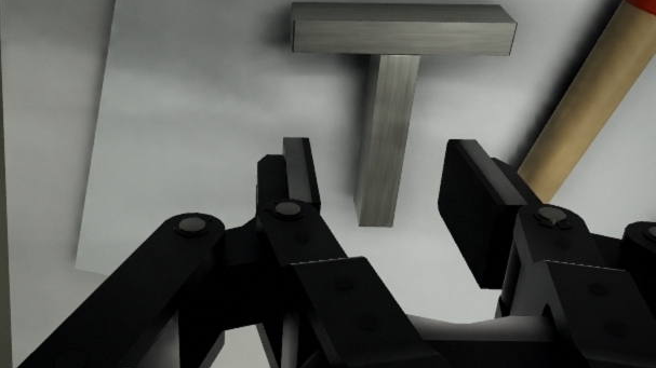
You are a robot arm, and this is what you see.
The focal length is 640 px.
[request] How much reach is still needed along the approach axis to get level with the point at (644, 93)?
A) 10 cm
B) 6 cm
C) 4 cm
[reply] C)
[request] What vertical correction in the tool frame aligns the tool tip with the point at (25, 191)?
A) 3 cm up
B) 3 cm down
[reply] B)
[request] Is 2 cm more than the distance from the fingertips to the point at (322, 114)?
A) No
B) Yes
[reply] A)
[request] How much more must the gripper move forward for its fingers to be level with the point at (25, 191)?
A) 15 cm
B) 5 cm
C) 9 cm
D) 3 cm
[reply] B)
